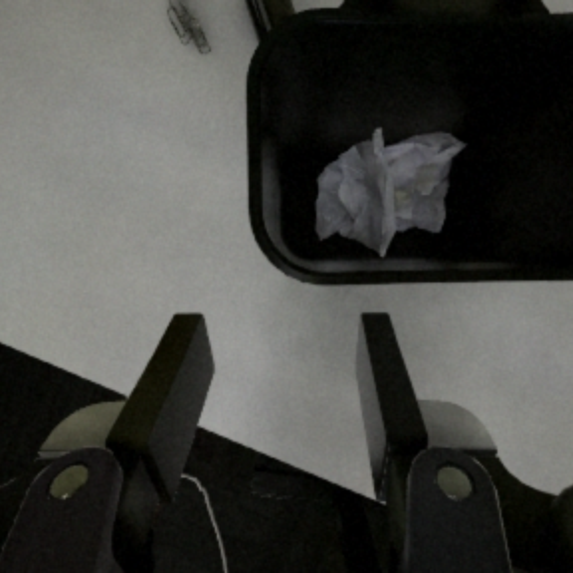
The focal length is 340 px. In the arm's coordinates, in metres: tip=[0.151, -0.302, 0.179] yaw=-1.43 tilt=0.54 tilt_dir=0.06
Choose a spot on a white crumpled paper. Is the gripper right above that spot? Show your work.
White crumpled paper: pixel (361, 217)
Going straight down, the gripper lands at: (289, 297)
Error right in the picture ≈ 0.058 m
Error up in the picture ≈ 0.067 m
Picture right, in the arm's axes = (cos(yaw), sin(yaw)) = (cos(-1.43), sin(-1.43)) = (0.140, -0.990)
Picture up, in the arm's axes = (-sin(yaw), cos(yaw)) = (0.990, 0.140)
Move = error right × picture right + error up × picture up = 0.058 × (0.140, -0.990) + 0.067 × (0.990, 0.140) = (0.074, -0.048) m
Goal = tip + move = (0.151, -0.302) + (0.074, -0.048) = (0.225, -0.350) m
Distance to move = √(0.074² + (-0.048)²) = 0.088 m
Lined up (within 0.02 m)? 0.088 ≥ 0.02, so no
